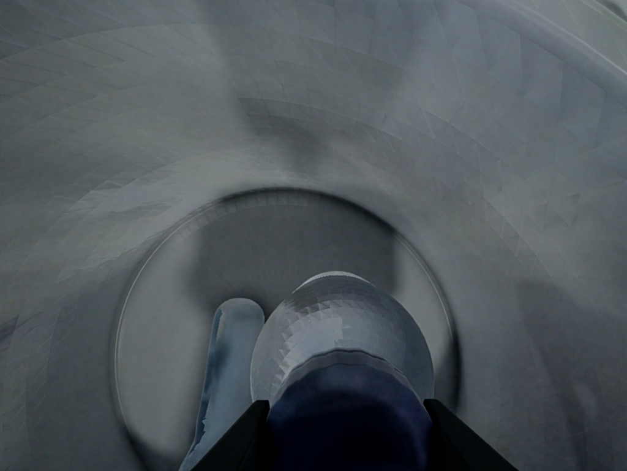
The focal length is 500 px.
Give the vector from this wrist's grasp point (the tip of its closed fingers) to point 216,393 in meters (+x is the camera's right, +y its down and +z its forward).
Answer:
(-0.060, 0.045, 0.162)

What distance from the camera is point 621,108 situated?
0.079 meters

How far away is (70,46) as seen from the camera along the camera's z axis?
11.9 centimetres

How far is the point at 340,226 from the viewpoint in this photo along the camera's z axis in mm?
312

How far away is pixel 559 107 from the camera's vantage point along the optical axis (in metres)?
0.089

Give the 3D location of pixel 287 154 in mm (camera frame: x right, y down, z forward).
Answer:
(-12, -37, 230)

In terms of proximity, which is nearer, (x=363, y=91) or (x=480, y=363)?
(x=363, y=91)

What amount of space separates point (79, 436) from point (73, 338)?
53mm

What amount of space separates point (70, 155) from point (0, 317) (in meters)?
0.087

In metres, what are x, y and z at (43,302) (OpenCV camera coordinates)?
(-0.128, 0.032, 0.238)

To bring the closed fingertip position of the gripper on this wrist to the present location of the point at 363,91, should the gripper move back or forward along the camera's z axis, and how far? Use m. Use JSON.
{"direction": "forward", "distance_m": 0.021}

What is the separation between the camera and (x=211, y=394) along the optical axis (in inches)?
10.78

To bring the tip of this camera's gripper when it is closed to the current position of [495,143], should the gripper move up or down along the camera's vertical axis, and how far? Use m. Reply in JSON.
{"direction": "up", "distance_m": 0.063}

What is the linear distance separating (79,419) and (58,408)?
2.0 cm

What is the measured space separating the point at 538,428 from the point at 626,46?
170 millimetres

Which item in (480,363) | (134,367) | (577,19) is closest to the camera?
(577,19)

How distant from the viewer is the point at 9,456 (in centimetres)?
22.4

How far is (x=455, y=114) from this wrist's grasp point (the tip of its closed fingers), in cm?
7.5

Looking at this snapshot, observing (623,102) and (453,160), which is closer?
(623,102)

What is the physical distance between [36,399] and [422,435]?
22.4cm

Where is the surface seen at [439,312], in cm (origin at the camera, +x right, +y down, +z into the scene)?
(7.8, 4.7, 30.8)

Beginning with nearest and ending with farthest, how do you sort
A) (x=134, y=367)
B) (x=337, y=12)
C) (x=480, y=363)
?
(x=337, y=12), (x=480, y=363), (x=134, y=367)

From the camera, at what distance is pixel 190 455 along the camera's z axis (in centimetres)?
26.7

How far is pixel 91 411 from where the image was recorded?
0.953ft

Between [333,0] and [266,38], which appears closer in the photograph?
[333,0]

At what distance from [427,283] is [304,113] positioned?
0.576 feet

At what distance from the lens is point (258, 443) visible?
92mm
